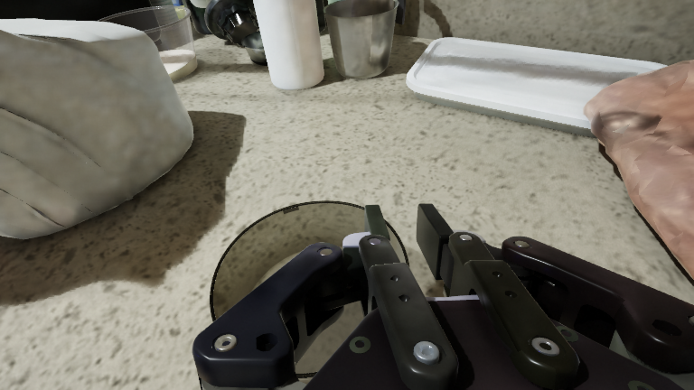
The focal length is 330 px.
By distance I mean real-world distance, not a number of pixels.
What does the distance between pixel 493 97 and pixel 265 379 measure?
34.2cm

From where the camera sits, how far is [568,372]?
64 millimetres

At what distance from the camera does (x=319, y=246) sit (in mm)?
121

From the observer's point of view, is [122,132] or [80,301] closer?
[80,301]

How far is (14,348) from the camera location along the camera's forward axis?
0.651 feet

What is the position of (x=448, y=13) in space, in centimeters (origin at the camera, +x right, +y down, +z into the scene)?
(15.3, -27.4, 49.4)

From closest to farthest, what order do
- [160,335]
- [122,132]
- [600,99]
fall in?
[160,335] < [122,132] < [600,99]

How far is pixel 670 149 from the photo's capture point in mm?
222

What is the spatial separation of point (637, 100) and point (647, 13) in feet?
0.71

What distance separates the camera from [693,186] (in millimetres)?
200

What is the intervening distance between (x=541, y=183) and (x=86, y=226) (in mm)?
378

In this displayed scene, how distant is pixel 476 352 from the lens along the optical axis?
0.08 meters

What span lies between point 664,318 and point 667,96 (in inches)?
10.31

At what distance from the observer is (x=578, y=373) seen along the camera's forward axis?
7.1cm

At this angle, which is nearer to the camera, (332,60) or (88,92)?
(88,92)

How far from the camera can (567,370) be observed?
64 mm

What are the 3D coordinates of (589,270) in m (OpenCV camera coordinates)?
(0.076, 0.024, 0.103)
